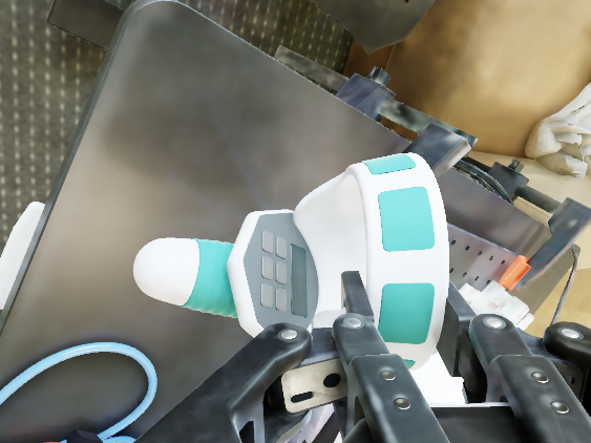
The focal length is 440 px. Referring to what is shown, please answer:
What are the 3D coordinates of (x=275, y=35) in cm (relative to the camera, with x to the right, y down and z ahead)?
(-4.2, -39.6, 93.6)

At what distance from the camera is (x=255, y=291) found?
7.29 inches

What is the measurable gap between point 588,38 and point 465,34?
293mm

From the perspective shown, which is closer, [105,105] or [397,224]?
[397,224]

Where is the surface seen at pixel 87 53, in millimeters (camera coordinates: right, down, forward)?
(-369, -299, 792)

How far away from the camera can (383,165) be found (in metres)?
0.168

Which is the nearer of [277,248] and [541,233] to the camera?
[277,248]

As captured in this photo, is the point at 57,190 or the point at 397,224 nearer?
the point at 397,224

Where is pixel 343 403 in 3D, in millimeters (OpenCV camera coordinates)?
(14, 51, 123)

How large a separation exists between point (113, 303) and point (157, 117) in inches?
4.65

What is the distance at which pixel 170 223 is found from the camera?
0.257 meters

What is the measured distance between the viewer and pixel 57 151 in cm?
85.1

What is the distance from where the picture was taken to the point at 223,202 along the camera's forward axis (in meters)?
0.267

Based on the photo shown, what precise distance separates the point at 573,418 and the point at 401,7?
55.9 centimetres

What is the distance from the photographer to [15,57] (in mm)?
747

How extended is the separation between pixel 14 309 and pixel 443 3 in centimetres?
77.4

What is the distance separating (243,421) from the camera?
0.309 ft

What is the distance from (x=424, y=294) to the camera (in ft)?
0.470

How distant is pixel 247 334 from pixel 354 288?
207 mm

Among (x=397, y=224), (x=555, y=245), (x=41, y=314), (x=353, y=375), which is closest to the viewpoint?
(x=353, y=375)

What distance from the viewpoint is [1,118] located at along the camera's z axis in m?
0.782

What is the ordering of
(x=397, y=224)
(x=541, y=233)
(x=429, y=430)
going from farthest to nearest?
(x=541, y=233)
(x=397, y=224)
(x=429, y=430)

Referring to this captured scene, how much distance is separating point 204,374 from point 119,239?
5.61 inches
